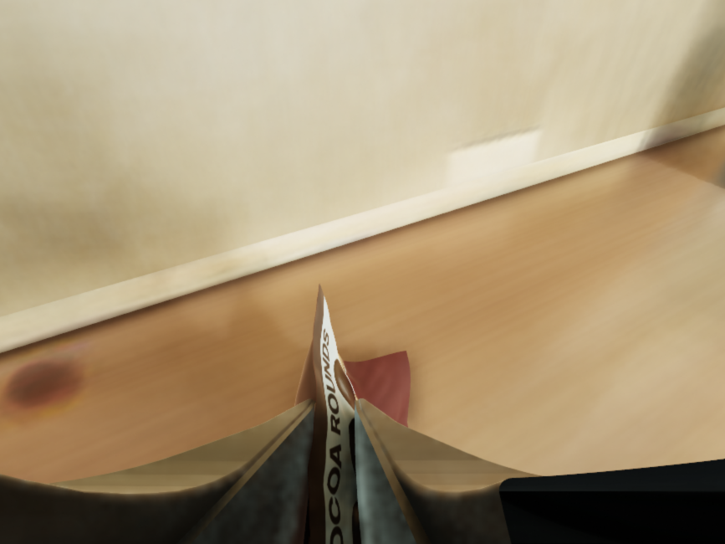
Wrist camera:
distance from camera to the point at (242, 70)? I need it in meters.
It's about 0.154 meters away.
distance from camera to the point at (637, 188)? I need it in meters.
It's about 0.293 meters away.
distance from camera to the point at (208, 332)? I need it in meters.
It's about 0.179 meters away.
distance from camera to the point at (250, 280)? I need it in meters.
It's about 0.207 meters away.
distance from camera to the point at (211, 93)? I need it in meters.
It's about 0.152 meters away.
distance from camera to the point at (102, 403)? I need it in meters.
It's about 0.150 meters away.
